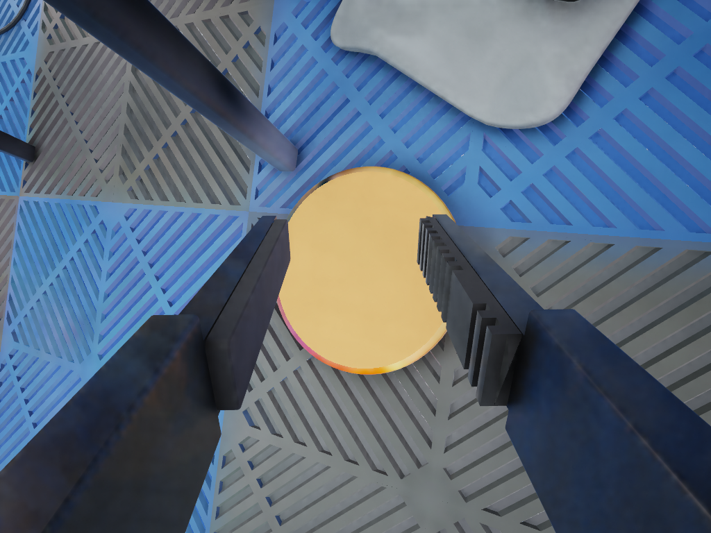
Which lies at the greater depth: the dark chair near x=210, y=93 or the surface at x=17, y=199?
The surface at x=17, y=199
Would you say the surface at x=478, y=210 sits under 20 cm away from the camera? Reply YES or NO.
NO
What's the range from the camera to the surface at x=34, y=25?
53 cm
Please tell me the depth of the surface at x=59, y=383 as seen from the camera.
47 cm
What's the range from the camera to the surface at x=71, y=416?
3 cm
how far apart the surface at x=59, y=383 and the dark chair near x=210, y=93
44 cm
